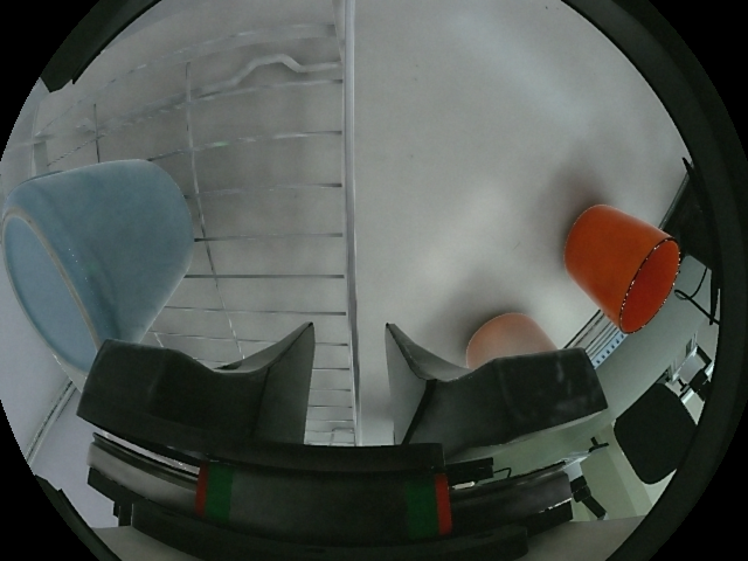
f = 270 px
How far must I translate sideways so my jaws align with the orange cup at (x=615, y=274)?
right 18.5 centimetres

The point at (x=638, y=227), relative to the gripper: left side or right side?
right

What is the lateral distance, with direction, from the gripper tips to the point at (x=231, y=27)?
left 8.0 centimetres

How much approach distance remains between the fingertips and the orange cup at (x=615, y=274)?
~1.1 centimetres

